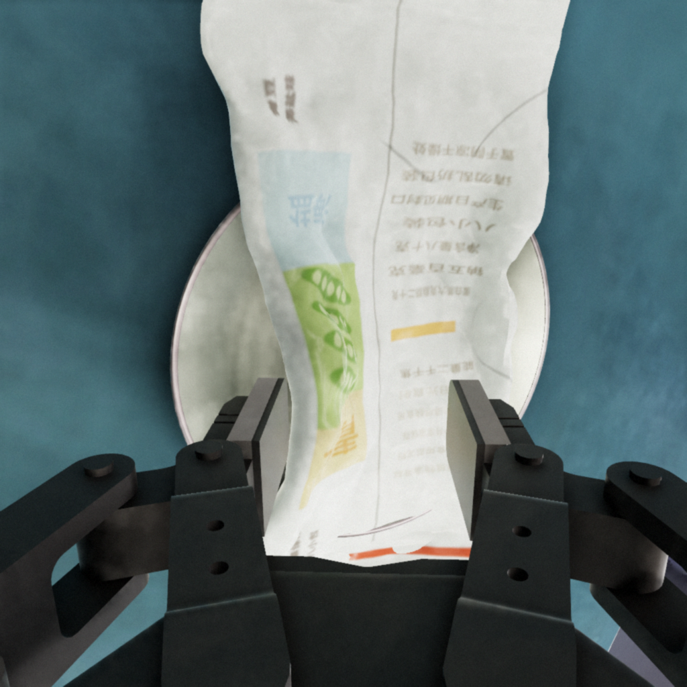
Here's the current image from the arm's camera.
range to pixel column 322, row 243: 17 cm
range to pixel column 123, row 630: 21 cm
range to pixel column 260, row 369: 20 cm
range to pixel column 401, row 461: 22 cm
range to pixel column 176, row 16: 16 cm
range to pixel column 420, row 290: 21 cm
